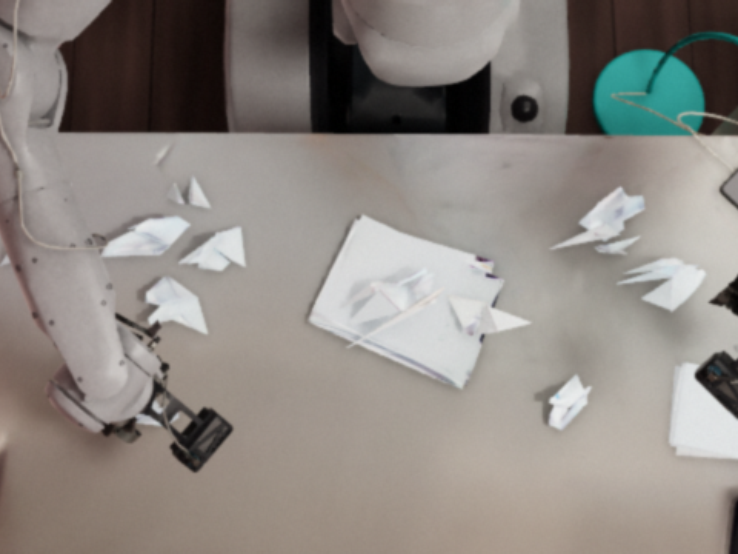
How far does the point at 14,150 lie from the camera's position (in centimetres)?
107.5

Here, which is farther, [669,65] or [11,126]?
[669,65]

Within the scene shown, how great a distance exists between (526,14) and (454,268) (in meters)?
0.677

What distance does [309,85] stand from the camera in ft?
6.313

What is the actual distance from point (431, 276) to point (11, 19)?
62.3cm

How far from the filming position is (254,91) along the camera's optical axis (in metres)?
1.939

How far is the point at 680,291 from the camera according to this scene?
147.0cm

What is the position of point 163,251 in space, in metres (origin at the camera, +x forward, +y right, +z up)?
(1.461, -0.267, 0.033)

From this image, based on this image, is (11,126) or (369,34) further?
(369,34)

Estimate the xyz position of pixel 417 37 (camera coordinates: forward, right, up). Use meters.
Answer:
(1.326, 0.057, 0.281)

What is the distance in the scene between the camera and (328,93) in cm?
215.9

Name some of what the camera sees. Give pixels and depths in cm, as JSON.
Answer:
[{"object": "white paper", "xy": [397, 297], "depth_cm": 143.3}]

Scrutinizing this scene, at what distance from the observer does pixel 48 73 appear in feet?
3.603

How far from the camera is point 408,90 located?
2.019m

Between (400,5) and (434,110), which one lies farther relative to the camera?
(434,110)

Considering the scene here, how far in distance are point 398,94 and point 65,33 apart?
3.322 feet

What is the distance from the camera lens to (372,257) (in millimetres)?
1487

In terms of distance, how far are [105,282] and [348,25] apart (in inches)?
21.28
